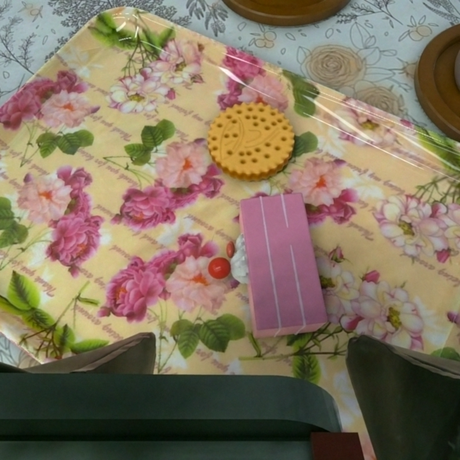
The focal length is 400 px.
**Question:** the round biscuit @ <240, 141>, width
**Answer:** 0.051 meters

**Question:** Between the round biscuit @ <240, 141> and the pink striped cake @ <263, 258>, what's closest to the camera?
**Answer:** the pink striped cake

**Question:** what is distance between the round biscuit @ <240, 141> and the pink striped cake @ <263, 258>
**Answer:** 0.082 meters

